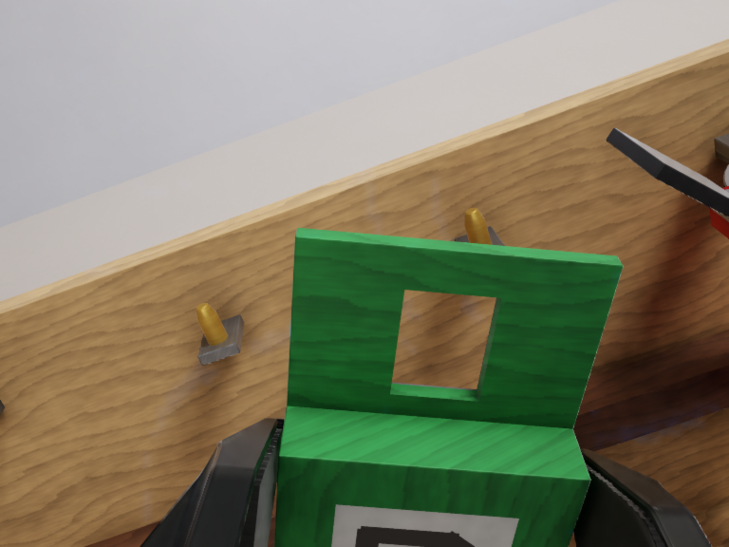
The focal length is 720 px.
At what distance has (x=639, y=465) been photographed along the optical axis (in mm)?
218

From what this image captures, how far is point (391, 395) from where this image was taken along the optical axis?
0.367 ft

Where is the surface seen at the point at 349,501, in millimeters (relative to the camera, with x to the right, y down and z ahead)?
(-2, 34, 108)

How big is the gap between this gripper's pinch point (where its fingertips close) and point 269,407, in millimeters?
84

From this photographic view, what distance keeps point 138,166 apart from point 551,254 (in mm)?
1384

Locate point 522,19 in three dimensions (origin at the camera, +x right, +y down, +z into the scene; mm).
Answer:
(299, -481, 1361)

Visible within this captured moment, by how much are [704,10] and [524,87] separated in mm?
230

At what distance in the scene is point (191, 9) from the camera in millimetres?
1288

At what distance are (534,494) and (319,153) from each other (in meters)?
0.738

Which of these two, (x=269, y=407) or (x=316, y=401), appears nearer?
(x=316, y=401)

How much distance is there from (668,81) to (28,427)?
0.186 metres

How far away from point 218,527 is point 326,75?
1344 mm

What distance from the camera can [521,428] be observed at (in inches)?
4.48

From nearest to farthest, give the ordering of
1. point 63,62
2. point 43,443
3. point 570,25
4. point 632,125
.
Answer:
point 632,125 < point 43,443 < point 570,25 < point 63,62

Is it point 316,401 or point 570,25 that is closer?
point 316,401

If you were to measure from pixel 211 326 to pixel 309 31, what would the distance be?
1243 mm

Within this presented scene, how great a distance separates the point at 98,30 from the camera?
1284 millimetres

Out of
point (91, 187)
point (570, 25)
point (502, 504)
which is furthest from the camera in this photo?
point (91, 187)

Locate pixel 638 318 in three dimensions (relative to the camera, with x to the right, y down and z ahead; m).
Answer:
(0.075, 0.012, 0.196)

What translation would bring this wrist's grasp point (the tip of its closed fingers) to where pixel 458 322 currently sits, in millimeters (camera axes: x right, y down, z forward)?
(15, -15, 70)

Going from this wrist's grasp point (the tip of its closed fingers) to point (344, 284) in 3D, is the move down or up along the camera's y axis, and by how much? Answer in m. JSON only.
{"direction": "up", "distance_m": 0.027}

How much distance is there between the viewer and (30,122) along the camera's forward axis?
133.3 centimetres

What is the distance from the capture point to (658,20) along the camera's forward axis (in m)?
0.835

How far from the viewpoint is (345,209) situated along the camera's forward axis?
176 millimetres

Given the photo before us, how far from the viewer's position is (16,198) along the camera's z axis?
4.547 feet

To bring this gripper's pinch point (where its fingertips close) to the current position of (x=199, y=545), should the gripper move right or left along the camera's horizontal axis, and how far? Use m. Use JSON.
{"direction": "left", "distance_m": 0.028}

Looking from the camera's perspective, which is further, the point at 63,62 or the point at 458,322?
the point at 63,62
